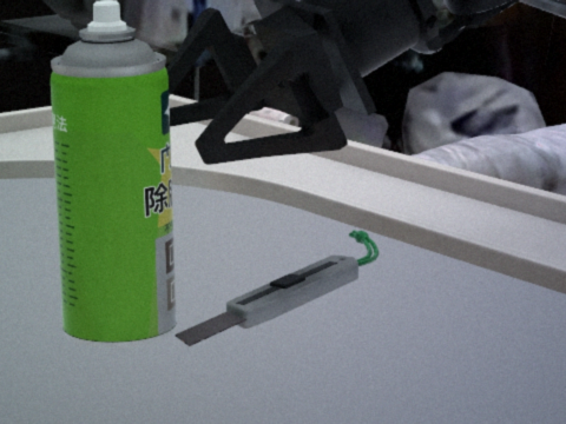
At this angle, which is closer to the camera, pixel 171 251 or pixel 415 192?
pixel 171 251

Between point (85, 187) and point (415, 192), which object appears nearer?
point (85, 187)

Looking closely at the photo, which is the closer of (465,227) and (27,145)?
(465,227)

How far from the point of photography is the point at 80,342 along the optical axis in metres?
0.969

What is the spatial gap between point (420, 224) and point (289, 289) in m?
0.162

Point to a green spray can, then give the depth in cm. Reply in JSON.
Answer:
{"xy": [118, 74], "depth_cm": 92.6}

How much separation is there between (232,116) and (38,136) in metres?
0.597

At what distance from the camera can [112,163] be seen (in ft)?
3.071

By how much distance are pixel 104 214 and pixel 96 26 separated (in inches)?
4.04

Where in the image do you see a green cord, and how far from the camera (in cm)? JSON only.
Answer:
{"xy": [367, 240], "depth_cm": 115.5}

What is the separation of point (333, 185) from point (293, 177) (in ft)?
0.138

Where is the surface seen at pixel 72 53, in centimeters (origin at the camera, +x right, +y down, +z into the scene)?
(-11.4, -8.6, 93.9)

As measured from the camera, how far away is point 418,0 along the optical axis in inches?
39.21

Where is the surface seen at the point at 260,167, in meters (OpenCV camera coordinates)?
(-0.018, -0.035, 1.372)

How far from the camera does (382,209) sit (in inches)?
48.72

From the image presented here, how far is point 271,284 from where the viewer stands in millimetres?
1029

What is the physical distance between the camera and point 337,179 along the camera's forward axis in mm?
1328

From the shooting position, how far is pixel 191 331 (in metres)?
0.968

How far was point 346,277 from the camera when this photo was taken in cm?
106.8
